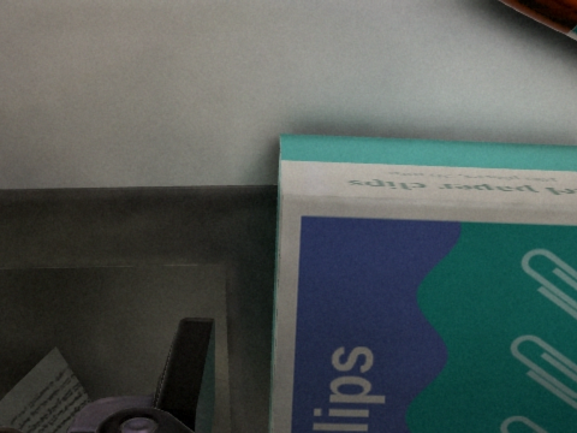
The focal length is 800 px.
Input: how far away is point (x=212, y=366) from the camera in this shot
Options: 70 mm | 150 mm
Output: 150 mm
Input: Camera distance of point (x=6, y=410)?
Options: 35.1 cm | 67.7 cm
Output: 35.1 cm
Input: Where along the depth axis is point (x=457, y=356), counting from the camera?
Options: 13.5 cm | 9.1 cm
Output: 13.5 cm
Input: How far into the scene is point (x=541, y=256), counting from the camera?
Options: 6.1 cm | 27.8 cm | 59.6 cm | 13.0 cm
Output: 13.0 cm
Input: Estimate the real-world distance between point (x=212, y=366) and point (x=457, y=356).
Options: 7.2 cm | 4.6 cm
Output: 4.6 cm
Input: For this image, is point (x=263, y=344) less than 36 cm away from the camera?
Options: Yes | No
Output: Yes
